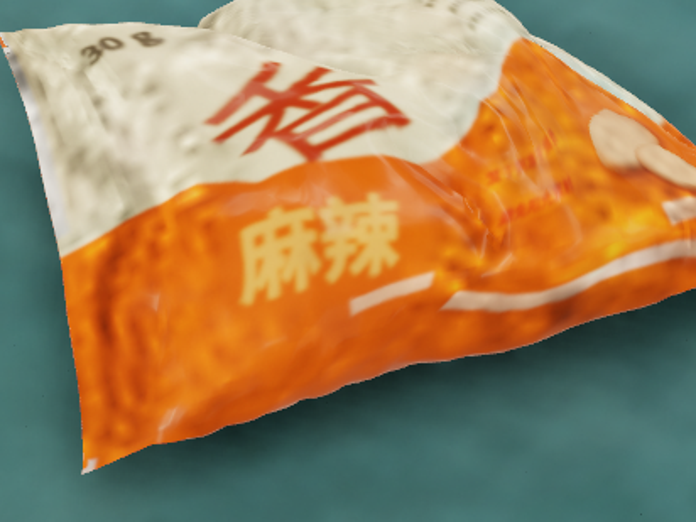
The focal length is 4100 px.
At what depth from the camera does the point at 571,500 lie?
67.0 cm

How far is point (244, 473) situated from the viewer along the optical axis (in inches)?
26.50

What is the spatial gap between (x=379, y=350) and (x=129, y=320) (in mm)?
41

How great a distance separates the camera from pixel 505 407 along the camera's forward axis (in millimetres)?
683

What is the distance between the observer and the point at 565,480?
67.3cm

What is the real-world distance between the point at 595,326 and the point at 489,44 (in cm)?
5.3

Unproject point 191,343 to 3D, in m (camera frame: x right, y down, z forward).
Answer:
(-0.025, 0.013, 0.658)

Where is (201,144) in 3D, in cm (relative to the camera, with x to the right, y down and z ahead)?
(-2.4, -1.9, 67.3)

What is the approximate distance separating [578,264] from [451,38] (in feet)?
0.152

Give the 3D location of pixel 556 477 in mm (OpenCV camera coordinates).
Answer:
(34, 36, 673)

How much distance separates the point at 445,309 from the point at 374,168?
0.026 metres

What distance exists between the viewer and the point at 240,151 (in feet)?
2.197

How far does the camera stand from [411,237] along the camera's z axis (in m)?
0.661

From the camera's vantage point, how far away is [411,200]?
2.180 feet

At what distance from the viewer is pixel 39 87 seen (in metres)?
0.699

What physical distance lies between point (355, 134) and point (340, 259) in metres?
0.022

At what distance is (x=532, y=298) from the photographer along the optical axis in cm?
66.4

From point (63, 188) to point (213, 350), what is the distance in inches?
1.79
